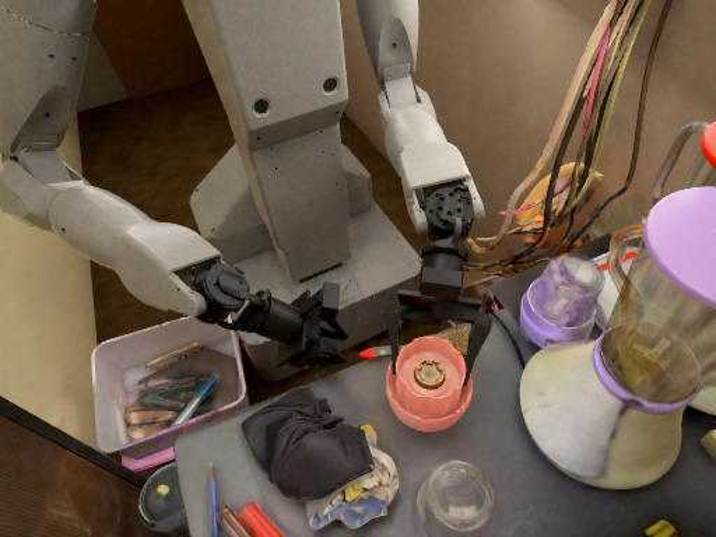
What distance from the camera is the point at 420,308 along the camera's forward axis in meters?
0.614

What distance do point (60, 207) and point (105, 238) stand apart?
107 millimetres

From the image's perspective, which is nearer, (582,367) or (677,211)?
(677,211)

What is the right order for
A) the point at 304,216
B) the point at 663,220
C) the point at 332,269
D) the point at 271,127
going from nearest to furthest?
the point at 663,220 < the point at 271,127 < the point at 304,216 < the point at 332,269

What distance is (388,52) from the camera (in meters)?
0.869

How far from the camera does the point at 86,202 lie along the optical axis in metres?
0.665

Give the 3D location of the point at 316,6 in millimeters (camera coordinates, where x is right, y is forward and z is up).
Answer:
(-59, 645, 376)

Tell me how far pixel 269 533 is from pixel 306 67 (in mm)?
661

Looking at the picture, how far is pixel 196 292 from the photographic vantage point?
1.876 ft

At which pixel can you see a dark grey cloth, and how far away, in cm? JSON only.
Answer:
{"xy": [311, 450], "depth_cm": 58.6}

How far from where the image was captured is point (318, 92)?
2.418 feet

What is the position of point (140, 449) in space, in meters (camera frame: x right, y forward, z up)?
(-0.450, 0.930, -0.375)

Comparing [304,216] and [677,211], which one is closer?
[677,211]

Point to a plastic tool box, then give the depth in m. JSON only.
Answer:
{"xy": [106, 360], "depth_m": 1.061}

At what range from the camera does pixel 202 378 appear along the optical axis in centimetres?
105.9

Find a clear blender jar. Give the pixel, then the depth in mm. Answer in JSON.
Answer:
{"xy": [680, 336], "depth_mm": 385}

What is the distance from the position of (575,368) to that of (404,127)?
1.511ft

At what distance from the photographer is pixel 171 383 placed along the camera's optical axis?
1.045 metres

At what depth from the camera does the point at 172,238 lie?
625mm

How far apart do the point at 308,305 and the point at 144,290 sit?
223mm
